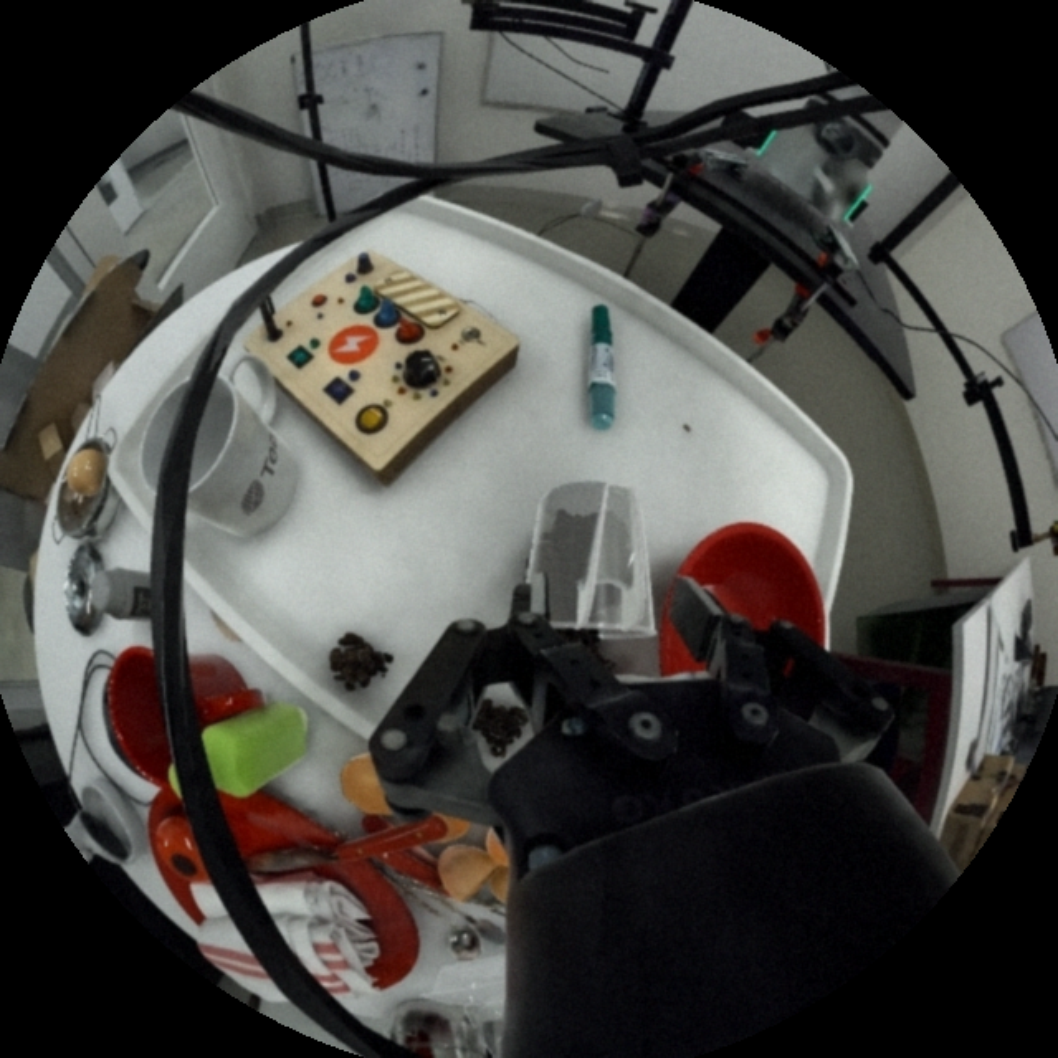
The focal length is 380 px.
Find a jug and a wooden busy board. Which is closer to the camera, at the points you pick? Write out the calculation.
Jug: at (612, 571), depth ≈ 17.1 cm
Wooden busy board: at (369, 397), depth ≈ 24.1 cm
Compare the depths: 17.1 < 24.1
Answer: jug
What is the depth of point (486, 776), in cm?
6.8
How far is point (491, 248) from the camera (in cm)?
33.5
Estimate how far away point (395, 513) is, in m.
0.257
